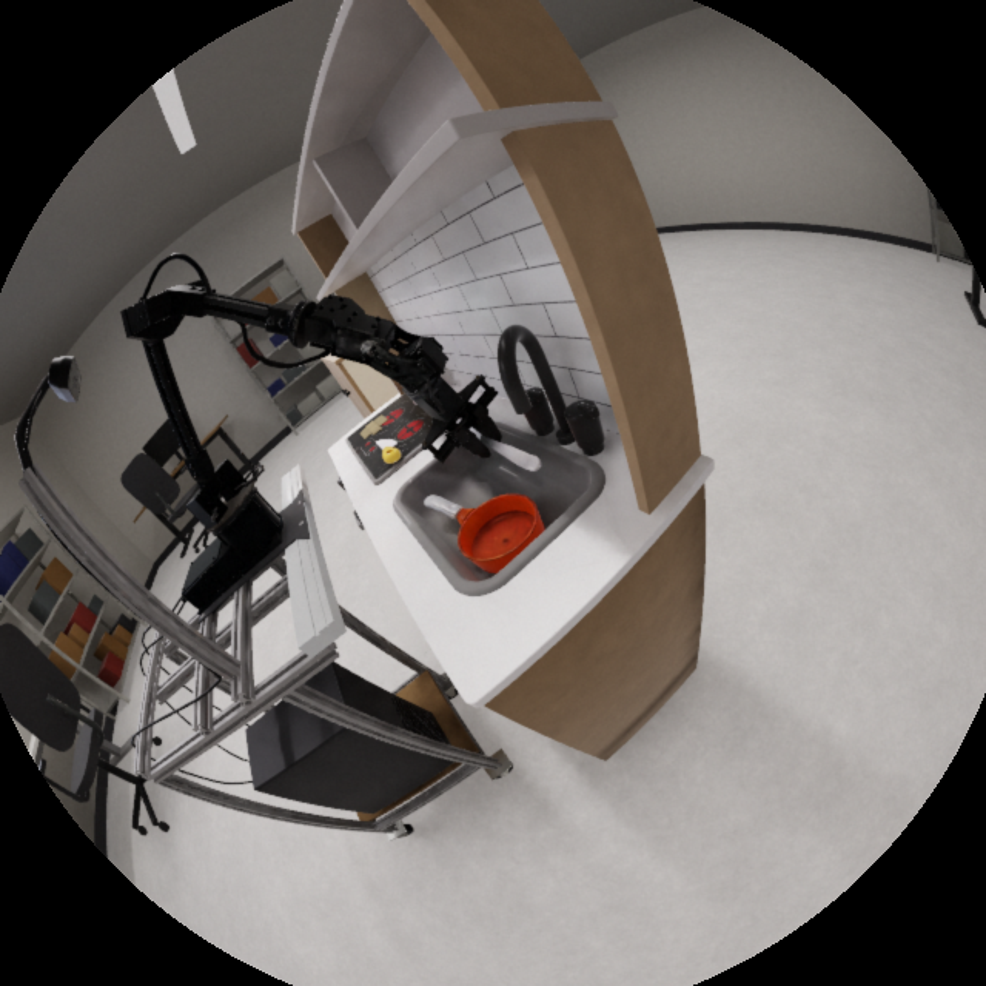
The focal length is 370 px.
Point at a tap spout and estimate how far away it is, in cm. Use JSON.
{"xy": [507, 353], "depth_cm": 27.3}
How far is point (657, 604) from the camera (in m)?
0.353
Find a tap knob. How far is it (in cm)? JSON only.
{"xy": [590, 435], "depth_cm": 33.5}
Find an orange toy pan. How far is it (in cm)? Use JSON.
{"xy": [506, 536], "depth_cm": 39.2}
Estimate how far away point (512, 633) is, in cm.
25.6
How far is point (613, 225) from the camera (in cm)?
15.9
